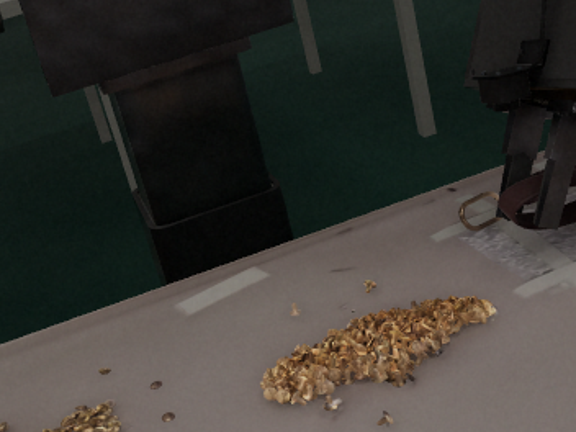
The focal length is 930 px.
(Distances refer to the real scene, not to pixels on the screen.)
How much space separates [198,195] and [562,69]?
540 mm

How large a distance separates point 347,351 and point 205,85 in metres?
0.513

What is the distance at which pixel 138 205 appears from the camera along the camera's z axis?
1119 mm

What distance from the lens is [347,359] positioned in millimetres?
568

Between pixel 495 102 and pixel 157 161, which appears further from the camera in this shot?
pixel 157 161

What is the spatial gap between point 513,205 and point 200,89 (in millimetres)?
480

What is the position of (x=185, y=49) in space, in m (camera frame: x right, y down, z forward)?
(-0.108, -0.175, 0.975)

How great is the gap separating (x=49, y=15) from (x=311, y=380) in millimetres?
538

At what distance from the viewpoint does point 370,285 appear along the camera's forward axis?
2.123 ft

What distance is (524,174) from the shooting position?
2.101 ft

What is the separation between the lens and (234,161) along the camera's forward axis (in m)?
1.046

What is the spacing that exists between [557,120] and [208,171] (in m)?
0.515

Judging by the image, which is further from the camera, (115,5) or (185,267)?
(185,267)

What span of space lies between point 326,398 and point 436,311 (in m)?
0.095

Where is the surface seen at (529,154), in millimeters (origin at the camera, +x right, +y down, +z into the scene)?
(164, -42, 643)

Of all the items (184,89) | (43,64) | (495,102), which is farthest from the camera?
(184,89)

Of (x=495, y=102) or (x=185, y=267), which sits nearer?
(x=495, y=102)

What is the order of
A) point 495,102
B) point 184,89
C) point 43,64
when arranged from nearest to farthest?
point 495,102 < point 43,64 < point 184,89

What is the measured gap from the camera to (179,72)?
39.10 inches

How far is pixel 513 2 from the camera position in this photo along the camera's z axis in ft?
2.102

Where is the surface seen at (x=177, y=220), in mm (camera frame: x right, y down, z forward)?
(-125, 5, 1048)

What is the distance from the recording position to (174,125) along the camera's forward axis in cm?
101.0

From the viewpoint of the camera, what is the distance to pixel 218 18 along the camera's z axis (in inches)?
38.40
